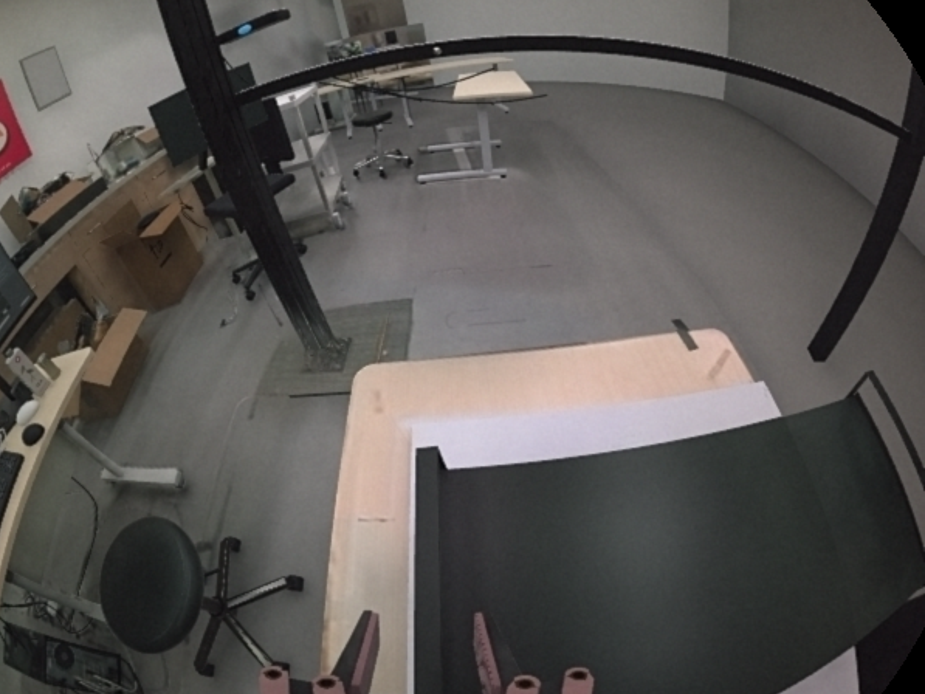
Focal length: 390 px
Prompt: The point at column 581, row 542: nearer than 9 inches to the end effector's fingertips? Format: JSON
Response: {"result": true}

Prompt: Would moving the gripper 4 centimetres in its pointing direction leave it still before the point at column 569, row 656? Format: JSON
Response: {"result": false}

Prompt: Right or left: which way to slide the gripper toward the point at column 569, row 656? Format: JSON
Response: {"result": "right"}

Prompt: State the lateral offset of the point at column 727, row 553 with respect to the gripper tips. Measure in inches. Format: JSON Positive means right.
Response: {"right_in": 7.8}

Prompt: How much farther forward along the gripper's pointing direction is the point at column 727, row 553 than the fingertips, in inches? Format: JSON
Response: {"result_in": 1.1}

